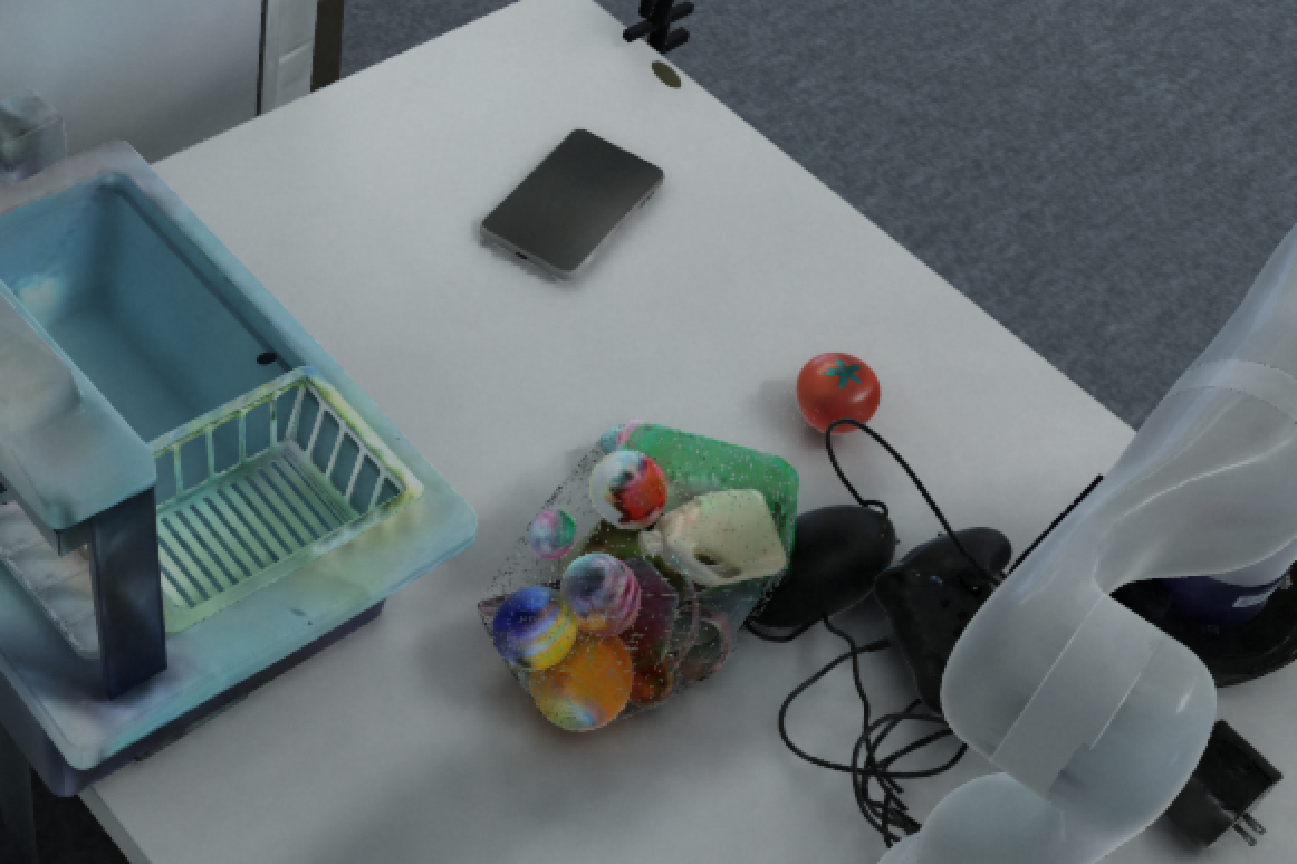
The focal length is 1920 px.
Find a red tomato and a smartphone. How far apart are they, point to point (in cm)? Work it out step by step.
Red tomato: at (820, 387), depth ≈ 135.6 cm
Smartphone: at (548, 219), depth ≈ 148.5 cm
Difference across the image ≈ 23.1 cm
Depth difference = 148.5 - 135.6 = 12.9 cm
Distance = √(difference across the image² + depth difference²) = √(23.1² + 12.9²) = 26.5 cm
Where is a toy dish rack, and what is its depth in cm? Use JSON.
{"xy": [356, 425], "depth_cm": 119.1}
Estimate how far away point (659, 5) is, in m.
1.65
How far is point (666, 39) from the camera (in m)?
1.69
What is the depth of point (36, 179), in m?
1.30
